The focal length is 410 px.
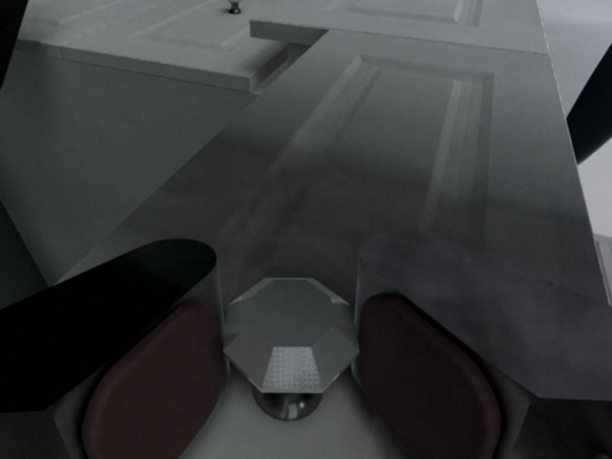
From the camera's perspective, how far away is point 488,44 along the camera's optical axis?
1.021 ft

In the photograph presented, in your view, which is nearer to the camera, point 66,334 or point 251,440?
point 66,334

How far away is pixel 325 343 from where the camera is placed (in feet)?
0.258

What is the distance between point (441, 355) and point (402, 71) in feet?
0.808

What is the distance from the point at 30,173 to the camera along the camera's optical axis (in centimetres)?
60.2

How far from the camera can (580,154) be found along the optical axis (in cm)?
108.0

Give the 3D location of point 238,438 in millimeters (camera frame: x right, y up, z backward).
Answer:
(-15, -47, -92)

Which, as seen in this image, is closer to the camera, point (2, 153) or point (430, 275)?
point (430, 275)

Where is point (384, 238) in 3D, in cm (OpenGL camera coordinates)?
(1.7, -0.2, -9.2)

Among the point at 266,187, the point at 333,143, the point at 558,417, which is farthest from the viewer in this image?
the point at 333,143

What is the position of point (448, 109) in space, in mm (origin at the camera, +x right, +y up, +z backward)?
(76, 64, -227)

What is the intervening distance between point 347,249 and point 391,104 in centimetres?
11.9

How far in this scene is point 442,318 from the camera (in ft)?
0.226

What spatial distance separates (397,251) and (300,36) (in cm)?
30.7

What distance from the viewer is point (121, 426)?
61mm

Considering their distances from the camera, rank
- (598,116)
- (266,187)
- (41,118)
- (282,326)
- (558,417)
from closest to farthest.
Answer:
(558,417)
(282,326)
(266,187)
(41,118)
(598,116)

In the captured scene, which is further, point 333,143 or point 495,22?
point 495,22

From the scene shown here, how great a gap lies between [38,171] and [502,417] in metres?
0.693

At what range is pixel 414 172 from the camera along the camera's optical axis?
0.584ft

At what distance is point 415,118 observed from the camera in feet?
0.710

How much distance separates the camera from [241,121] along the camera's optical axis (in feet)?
0.677

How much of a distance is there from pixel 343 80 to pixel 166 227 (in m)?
0.162

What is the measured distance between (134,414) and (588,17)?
111.1cm
